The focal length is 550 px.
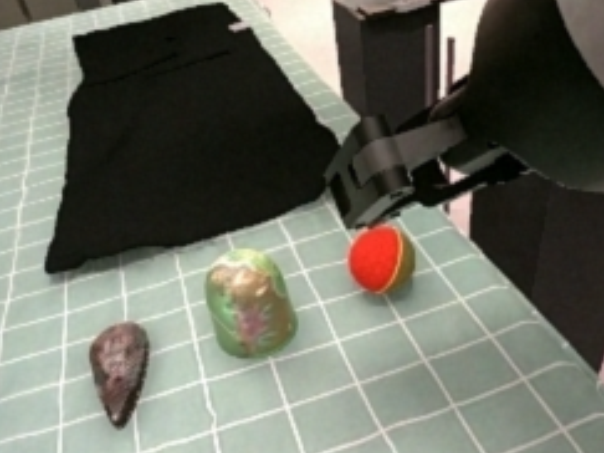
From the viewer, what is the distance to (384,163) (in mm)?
172

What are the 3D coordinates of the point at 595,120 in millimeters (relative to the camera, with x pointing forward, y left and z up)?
(129, -69, 24)

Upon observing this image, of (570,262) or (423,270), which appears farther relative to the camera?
(570,262)

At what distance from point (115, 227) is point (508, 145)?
42.3cm

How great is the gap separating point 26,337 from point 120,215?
151 mm

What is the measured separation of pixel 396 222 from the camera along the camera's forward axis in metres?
0.469

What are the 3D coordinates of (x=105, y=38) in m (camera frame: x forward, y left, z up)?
(0.952, 0.312, 0.296)

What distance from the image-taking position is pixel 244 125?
649mm

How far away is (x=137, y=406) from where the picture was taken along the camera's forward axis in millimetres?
354

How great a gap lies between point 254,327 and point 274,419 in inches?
2.38

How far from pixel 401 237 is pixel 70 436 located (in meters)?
0.250

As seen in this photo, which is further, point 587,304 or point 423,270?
point 587,304

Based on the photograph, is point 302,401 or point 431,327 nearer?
point 302,401

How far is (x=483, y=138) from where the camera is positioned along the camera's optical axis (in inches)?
6.55

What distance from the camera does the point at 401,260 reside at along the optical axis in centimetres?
37.8

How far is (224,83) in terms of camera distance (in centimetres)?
75.7

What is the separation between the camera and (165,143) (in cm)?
64.2
